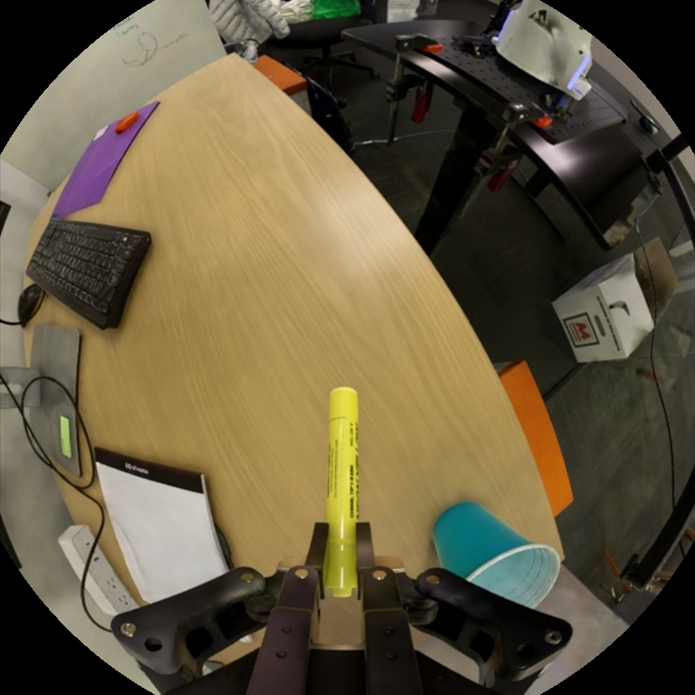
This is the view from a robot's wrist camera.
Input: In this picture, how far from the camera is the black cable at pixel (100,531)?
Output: around 19.0 cm
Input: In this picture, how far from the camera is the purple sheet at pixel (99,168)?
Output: around 30.9 cm
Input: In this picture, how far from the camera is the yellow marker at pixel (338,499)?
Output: around 12.2 cm
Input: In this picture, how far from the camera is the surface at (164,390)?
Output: around 26.2 cm
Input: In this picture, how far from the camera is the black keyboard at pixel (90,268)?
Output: around 26.1 cm
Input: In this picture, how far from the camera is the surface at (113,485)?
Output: around 24.5 cm
